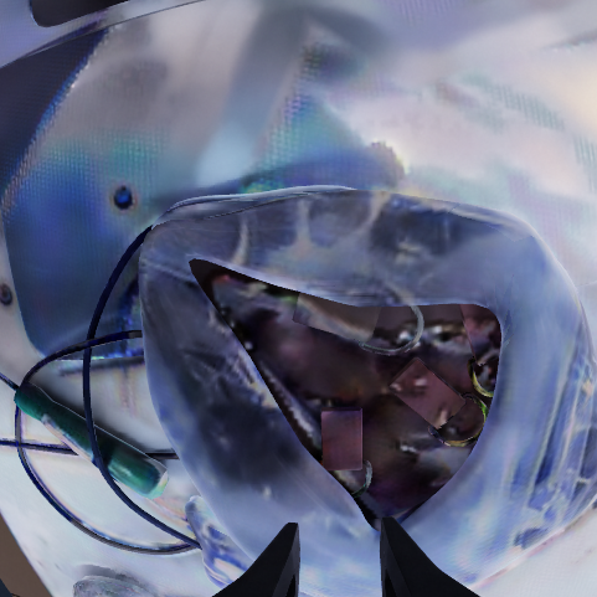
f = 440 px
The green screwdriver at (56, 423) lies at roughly 7.6 in from the camera.
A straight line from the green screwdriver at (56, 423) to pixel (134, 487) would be 2.0 in long.
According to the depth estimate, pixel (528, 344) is 4.6 in from the camera.
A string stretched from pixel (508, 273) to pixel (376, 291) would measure 1.6 in.
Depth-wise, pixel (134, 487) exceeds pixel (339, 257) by 2.4 in.
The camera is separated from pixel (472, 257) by 4.7 in.
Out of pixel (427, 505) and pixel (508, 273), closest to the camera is pixel (508, 273).
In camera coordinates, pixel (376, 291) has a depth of 5.2 in.
